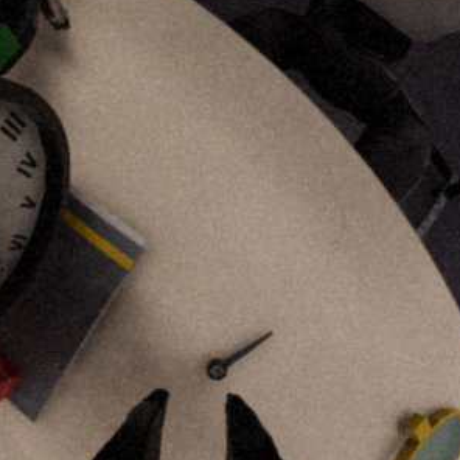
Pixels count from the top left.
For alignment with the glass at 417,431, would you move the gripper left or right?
right
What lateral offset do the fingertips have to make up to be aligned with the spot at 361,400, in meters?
right by 0.109 m
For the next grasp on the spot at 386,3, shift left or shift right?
right
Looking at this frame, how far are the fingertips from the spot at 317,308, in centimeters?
9.7 cm
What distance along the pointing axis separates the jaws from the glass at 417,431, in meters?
0.012 m
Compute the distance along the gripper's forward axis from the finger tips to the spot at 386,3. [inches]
3.8 in
